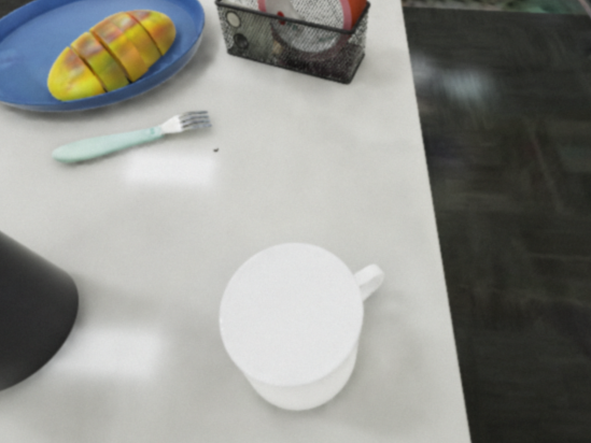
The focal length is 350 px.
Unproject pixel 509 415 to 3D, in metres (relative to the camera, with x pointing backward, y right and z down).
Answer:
(-1.103, 0.676, 0.604)

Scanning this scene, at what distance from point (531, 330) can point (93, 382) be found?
1.41 meters

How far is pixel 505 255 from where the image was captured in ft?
4.47

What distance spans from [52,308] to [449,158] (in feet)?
5.55

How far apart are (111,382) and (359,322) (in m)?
0.17

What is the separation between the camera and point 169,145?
12.96 inches

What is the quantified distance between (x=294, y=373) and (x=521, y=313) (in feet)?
4.60

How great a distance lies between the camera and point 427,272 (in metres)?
0.25

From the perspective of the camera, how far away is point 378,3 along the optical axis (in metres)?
0.44

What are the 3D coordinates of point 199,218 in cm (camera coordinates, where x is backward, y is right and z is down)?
(-28.8, -7.4, -0.4)

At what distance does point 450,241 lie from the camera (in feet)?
4.62

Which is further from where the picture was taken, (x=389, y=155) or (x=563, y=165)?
(x=563, y=165)

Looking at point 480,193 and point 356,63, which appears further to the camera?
point 480,193

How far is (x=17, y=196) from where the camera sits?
1.014 ft

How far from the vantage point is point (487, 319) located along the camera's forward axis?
124.7cm

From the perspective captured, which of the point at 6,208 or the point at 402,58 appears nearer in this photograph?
the point at 6,208

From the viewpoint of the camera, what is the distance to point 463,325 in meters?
1.25
